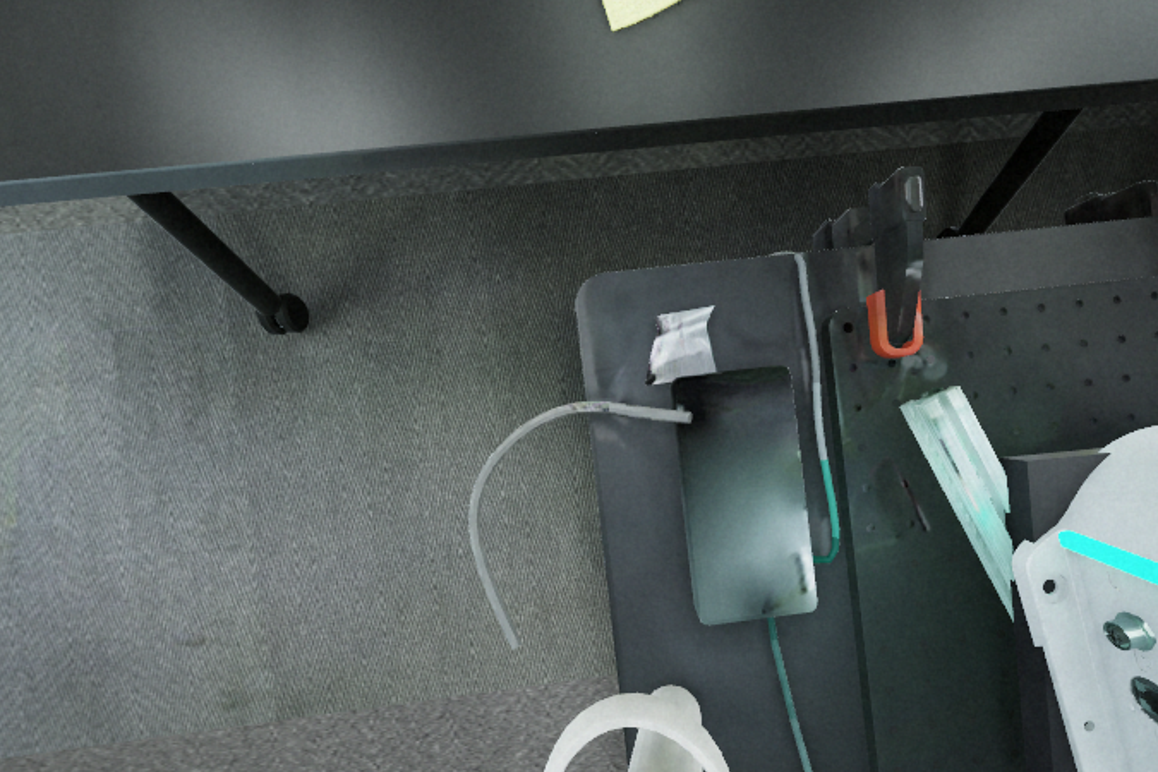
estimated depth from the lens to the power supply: 29.3 cm
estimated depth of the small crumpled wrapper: 31.1 cm
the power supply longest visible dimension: 14.8 cm
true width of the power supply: 7.3 cm
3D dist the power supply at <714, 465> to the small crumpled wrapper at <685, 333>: 8.4 cm
